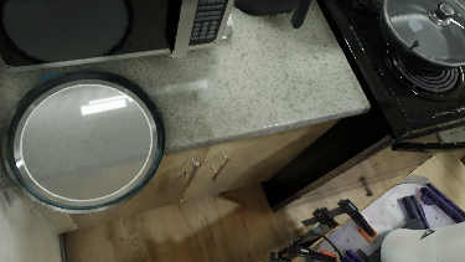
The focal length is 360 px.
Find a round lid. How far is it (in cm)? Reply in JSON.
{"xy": [104, 133], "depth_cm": 74.8}
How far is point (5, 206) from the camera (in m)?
0.73
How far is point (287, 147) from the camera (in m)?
1.16
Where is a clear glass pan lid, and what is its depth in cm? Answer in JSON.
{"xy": [430, 11], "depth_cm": 89.0}
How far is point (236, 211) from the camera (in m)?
1.61
